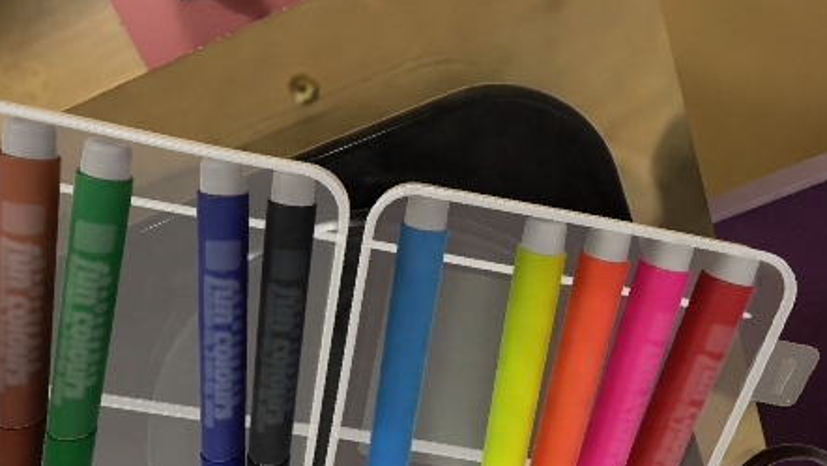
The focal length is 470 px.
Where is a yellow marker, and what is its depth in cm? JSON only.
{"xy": [504, 450], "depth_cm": 12.4}
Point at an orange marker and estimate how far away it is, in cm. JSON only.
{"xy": [588, 279], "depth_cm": 11.2}
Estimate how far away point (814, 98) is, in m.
1.109
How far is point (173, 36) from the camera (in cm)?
104.4
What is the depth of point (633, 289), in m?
0.117
